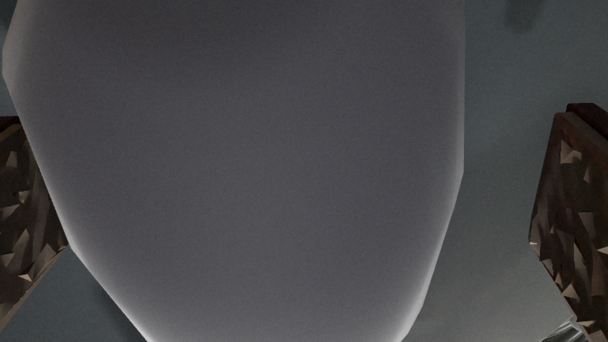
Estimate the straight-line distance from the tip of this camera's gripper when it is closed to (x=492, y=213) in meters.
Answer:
0.078

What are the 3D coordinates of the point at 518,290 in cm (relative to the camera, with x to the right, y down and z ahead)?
(7.4, 4.1, 16.7)

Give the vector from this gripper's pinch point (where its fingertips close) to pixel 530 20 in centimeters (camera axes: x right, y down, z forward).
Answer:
(4.4, -3.0, 1.4)

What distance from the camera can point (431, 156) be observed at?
45 millimetres

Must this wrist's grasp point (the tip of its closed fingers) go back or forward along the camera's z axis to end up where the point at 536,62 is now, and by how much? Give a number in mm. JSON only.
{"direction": "forward", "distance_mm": 21}

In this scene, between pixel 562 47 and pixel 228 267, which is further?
pixel 562 47

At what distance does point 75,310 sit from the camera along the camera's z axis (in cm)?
14.1

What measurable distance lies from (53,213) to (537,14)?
0.297ft

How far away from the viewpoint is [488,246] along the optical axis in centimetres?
14.4

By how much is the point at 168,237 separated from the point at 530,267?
5.70 inches

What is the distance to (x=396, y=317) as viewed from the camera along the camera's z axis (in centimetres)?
6.1

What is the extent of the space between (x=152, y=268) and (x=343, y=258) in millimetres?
18

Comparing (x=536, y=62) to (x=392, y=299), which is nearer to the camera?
(x=392, y=299)

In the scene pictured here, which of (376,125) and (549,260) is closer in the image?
(376,125)

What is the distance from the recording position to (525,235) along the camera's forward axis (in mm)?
142

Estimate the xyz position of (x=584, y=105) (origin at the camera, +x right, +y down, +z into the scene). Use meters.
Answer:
(0.039, -0.009, 0.067)

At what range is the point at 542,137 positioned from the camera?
112 mm

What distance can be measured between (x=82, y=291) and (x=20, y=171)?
7.7cm

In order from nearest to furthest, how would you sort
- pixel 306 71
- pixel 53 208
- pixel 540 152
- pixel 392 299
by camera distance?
1. pixel 306 71
2. pixel 392 299
3. pixel 53 208
4. pixel 540 152

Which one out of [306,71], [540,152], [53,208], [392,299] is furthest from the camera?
[540,152]

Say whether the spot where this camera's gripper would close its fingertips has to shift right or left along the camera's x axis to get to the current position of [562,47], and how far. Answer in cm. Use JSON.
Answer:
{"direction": "right", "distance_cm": 5.3}

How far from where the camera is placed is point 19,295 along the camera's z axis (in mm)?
68

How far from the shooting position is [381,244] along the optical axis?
46 mm

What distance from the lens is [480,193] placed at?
125 mm

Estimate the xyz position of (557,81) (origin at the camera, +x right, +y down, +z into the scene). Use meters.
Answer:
(0.053, -0.019, 0.100)

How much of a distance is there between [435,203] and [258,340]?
0.023 metres
